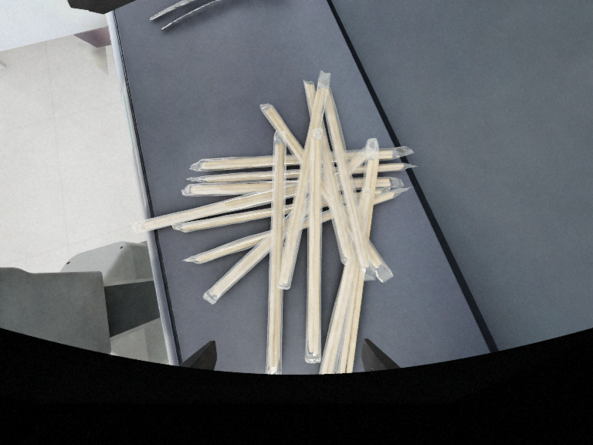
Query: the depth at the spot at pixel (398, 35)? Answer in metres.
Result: 0.208 meters.
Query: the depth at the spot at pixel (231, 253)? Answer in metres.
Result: 0.222 meters.
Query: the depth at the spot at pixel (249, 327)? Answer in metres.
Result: 0.207 meters.
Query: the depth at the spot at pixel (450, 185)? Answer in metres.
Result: 0.203 meters.
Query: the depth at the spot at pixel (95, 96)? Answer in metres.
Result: 1.252 meters.
